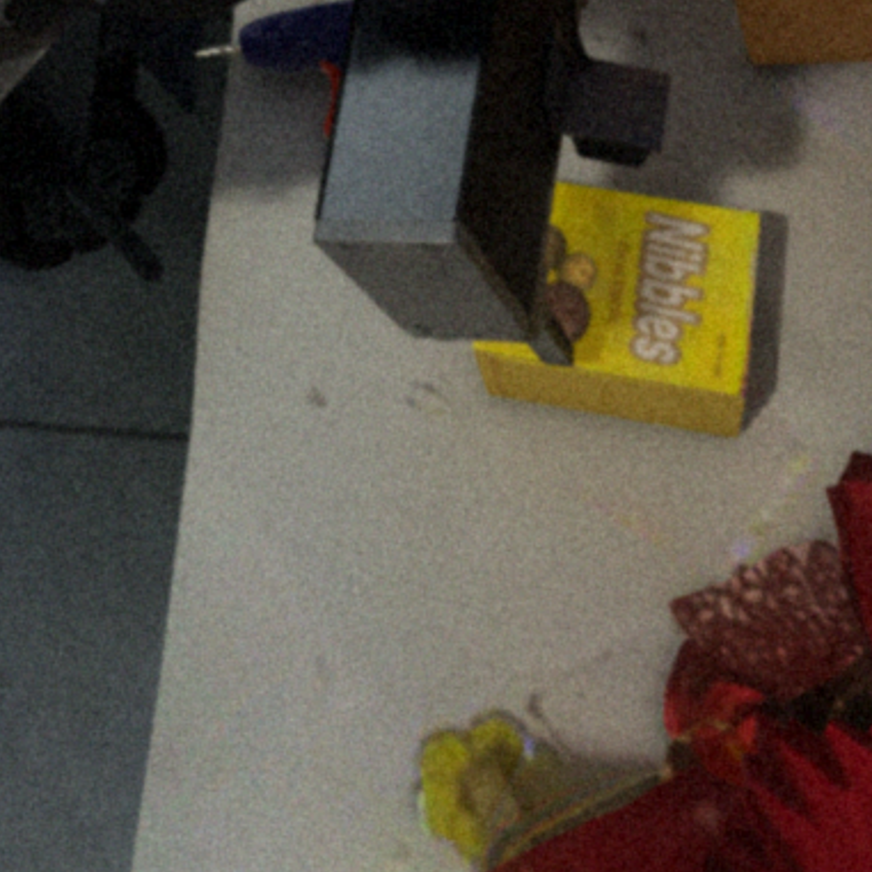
Operator: Estimate the yellow decoration's real width, not how big it looks in the image. Tell me briefly.
Robot: roughly 4.0 centimetres
Operator: camera to the yellow decoration distance pls
Answer in a sentence.
Robot: The yellow decoration sits about 53.9 centimetres away.
